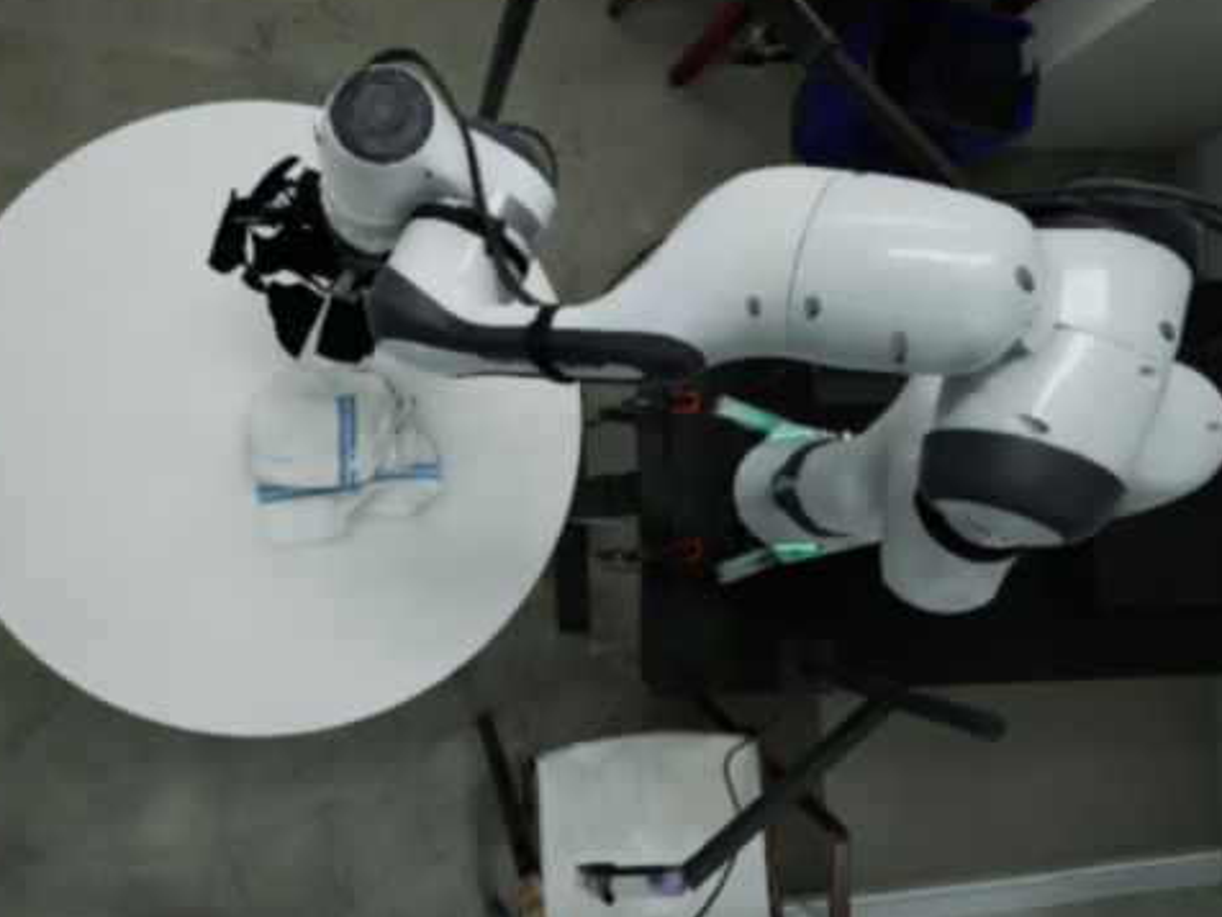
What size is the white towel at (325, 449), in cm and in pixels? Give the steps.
Real span: about 24.2 cm
Opposite edges: (249, 469), (420, 426)
Span in the image = sqrt((420 - 249)^2 + (469 - 426)^2) = 176 px
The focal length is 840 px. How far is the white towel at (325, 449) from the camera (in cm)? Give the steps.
Depth = focal length * real span / span in the image = 840 * 24.2 / 176 = 115.5 cm
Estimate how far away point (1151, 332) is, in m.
0.449
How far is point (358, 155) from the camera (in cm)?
55.2
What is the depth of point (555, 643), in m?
1.943
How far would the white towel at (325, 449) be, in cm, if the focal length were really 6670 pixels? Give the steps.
Depth = focal length * real span / span in the image = 6670 * 24.2 / 176 = 917.1 cm
